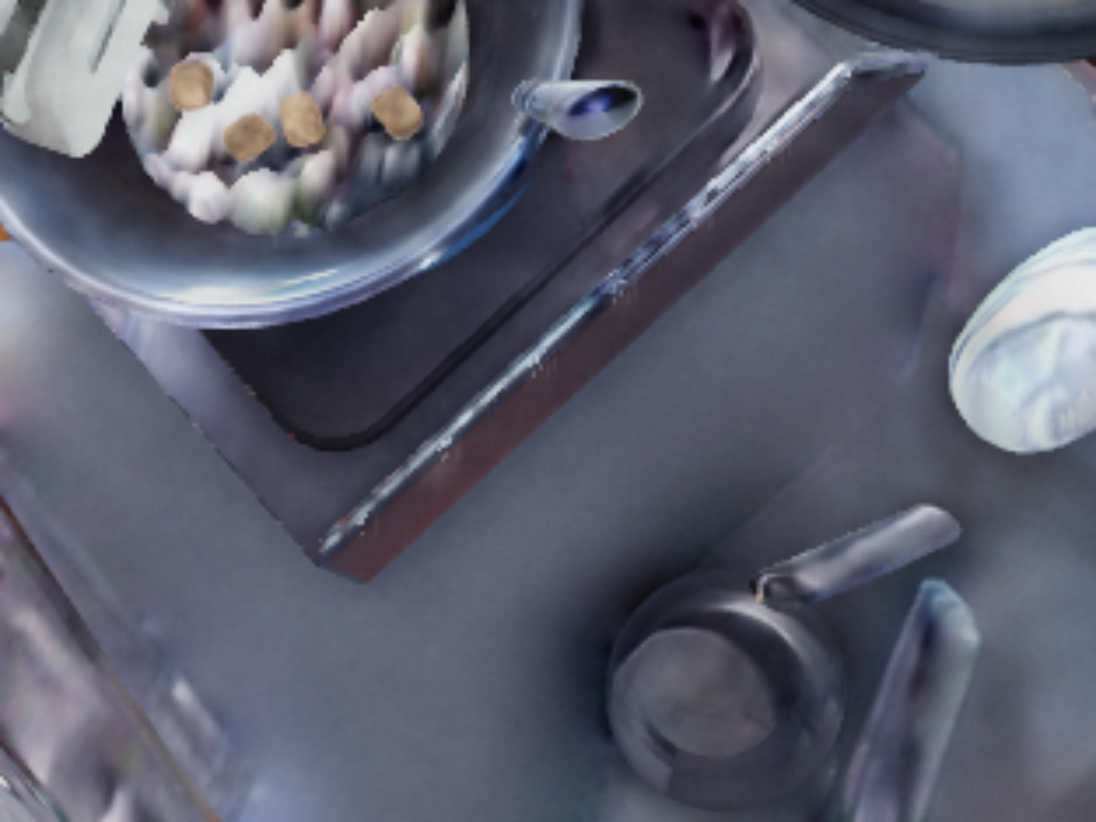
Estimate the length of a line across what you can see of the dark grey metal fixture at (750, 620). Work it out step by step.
Physical size ≈ 8.7 cm
Opposite edges: (678, 577), (843, 676)
Apparent size = √((843 − 678)² + (676 − 577)²) = 192 px
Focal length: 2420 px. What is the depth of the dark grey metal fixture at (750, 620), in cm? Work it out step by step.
Depth = focal length × physical size / apparent size = 2420 × 8.7 / 192 = 109.7 cm
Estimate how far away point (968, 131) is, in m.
1.155
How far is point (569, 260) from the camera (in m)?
1.056
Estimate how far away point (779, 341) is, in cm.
114.6
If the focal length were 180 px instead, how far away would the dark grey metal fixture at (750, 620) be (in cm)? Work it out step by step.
Depth = focal length × physical size / apparent size = 180 × 8.7 / 192 = 8.2 cm
